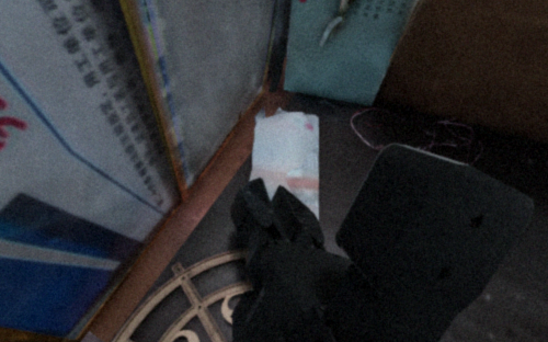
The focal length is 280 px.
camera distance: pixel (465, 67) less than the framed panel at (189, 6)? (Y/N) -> N
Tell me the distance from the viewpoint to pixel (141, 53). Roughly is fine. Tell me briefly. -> 17 centimetres, roughly.
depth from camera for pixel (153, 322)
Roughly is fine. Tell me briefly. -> Around 24 centimetres.
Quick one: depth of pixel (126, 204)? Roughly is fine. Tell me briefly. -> Around 24 centimetres.
